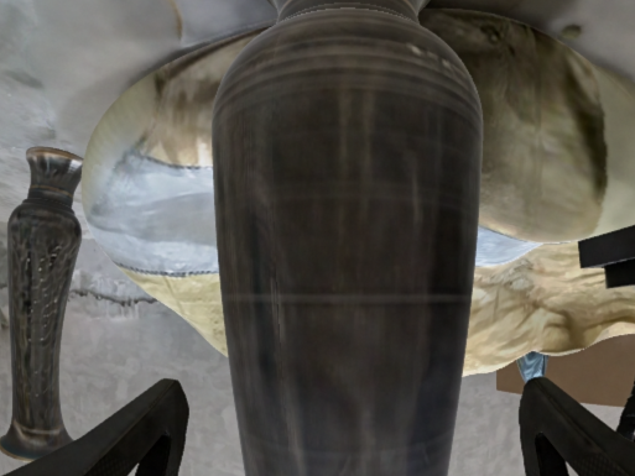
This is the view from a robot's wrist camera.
### Tell me the sideways offset of the surface at (579, 341) relative to the end effector. Answer in a sentence.
The left/right displacement of the surface at (579, 341) relative to the tool tip is 9.8 inches right.

### How far to the side of the end effector does the surface at (458, 351) lie? Answer in a sentence.
Compared with the fingertips, the surface at (458, 351) sits off to the side by 1.1 inches right.

### How far is the surface at (579, 341) beyond where the jaws currently end, along the gripper axis? Answer in a sentence.
The fingertips would come level with the surface at (579, 341) after a forward move of 8.1 inches.

### Seen from my wrist camera, is the surface at (458, 351) above or below my line, and how far? Answer in a sentence.
The TCP, moving up or down in the tool frame to center on the surface at (458, 351), needs to go 0.4 inches up.

### How far ahead of the fingertips is the surface at (458, 351), measured along the gripper's pointing direction? Answer in a sentence.
Counting only the direction the gripper points, the surface at (458, 351) is ahead of the jaw tips by 0.4 inches.

